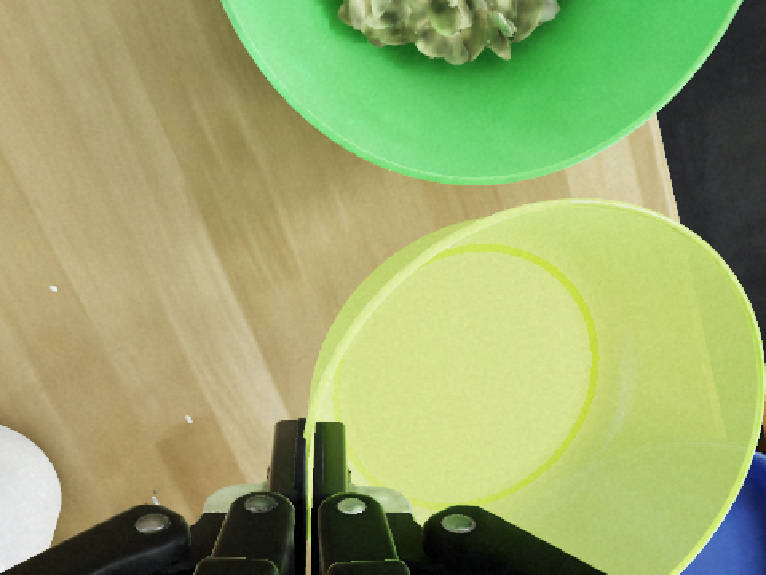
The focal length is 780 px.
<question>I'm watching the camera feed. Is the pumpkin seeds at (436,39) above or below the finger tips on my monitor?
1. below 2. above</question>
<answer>2</answer>
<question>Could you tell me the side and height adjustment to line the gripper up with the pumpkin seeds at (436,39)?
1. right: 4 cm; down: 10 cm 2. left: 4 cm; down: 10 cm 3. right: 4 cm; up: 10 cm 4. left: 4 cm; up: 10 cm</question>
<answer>3</answer>
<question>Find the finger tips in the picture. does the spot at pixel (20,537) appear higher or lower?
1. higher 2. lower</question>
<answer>2</answer>
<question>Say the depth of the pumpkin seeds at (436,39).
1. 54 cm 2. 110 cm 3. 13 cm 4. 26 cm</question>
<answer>4</answer>
